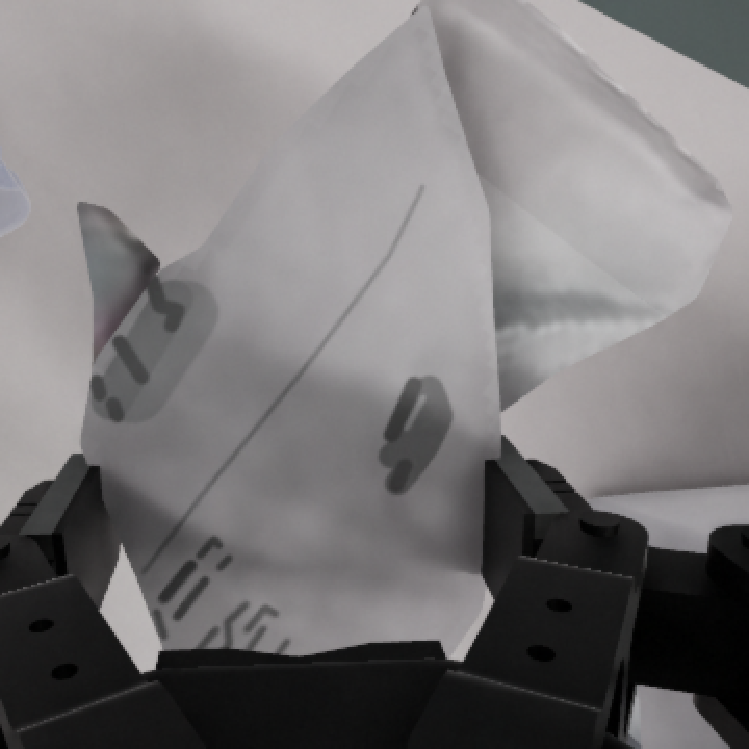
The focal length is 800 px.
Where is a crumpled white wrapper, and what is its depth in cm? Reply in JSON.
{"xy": [236, 375], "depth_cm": 13.3}
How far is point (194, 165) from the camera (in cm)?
37.1
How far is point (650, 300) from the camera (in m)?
0.139
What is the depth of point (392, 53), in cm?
12.5
